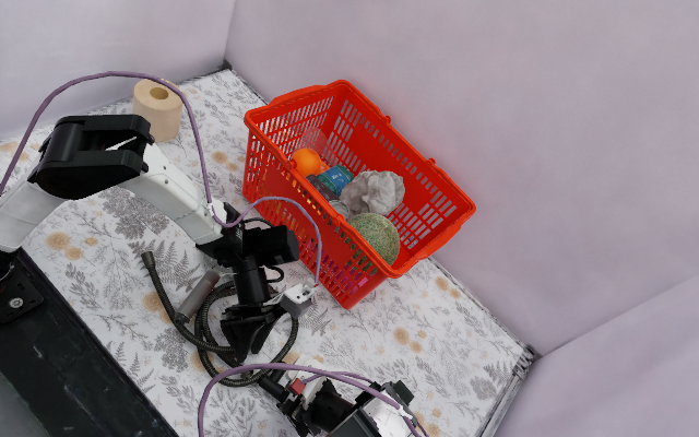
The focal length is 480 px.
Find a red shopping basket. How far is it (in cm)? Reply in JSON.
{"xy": [282, 106], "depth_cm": 101.7}
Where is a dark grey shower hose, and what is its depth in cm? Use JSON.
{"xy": [216, 349], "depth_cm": 87.5}
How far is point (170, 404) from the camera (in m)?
0.823
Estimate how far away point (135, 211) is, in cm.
101.2
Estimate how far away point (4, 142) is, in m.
1.004
